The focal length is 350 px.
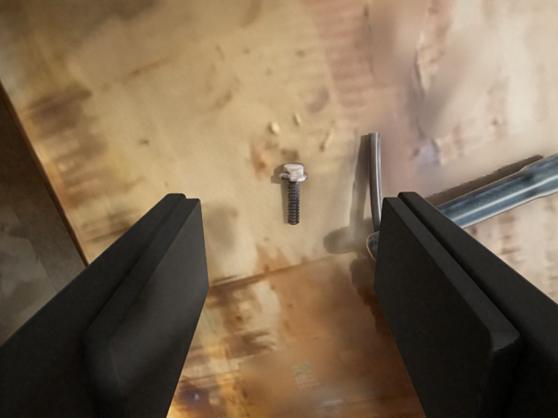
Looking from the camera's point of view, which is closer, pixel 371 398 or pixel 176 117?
pixel 176 117

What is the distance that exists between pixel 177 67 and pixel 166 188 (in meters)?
0.056

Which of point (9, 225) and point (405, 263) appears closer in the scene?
point (405, 263)

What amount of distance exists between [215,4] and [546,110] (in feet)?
0.455

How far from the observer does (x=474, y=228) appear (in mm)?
154

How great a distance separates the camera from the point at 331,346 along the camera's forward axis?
0.180 meters

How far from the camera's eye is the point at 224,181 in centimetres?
16.5

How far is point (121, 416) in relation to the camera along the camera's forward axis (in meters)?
0.038

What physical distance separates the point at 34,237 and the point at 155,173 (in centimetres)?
149.2

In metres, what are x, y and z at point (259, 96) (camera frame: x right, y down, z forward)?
(-0.009, -0.049, 0.152)

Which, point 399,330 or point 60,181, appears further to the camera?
point 60,181

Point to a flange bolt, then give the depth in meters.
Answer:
[288,173], 0.150 meters

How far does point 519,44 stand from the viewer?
0.133 meters

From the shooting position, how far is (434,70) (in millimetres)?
140

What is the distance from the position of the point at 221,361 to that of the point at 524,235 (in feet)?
0.526

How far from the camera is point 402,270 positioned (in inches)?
2.37

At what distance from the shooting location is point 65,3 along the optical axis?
154 mm

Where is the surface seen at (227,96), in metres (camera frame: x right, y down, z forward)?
(-0.023, -0.050, 0.154)
